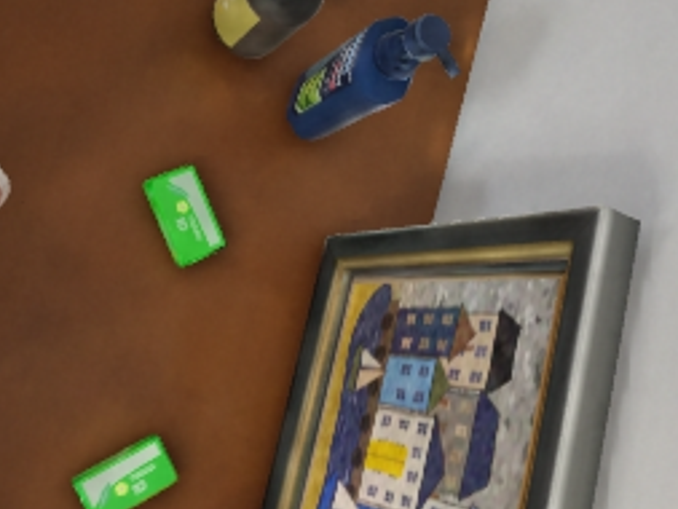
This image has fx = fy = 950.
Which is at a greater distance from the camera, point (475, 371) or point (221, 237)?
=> Point (221, 237) is the farther one.
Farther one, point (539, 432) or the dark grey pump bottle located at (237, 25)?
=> The dark grey pump bottle located at (237, 25) is more distant.
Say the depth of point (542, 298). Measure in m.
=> Around 0.687 meters.
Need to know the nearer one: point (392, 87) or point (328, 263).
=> Point (392, 87) is nearer the lens.
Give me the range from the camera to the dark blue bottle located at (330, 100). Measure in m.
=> Roughly 0.841 meters.
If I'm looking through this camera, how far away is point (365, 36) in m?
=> It's 0.795 meters away.
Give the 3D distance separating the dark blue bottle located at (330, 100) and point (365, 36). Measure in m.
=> approx 0.072 meters
